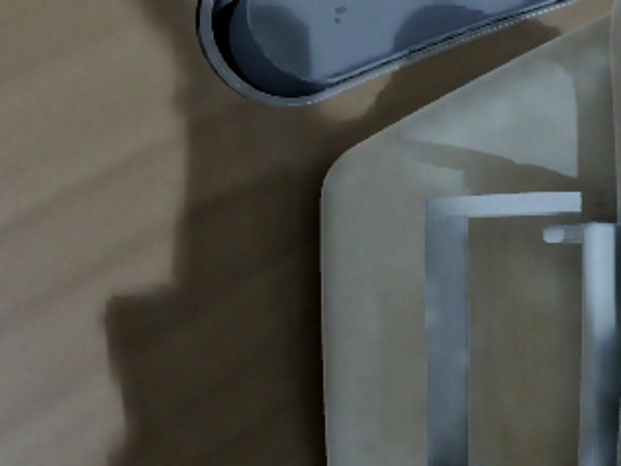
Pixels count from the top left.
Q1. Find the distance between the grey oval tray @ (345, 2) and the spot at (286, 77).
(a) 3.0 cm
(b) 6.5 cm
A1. b

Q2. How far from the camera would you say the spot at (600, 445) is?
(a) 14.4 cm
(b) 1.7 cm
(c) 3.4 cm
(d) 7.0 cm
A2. d

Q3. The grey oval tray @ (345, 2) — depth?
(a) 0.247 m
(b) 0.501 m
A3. a

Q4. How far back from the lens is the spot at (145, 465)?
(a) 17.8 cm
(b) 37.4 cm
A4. a

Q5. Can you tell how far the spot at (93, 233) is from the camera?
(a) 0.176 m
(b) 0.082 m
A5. a

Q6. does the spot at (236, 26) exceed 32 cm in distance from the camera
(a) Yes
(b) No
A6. b

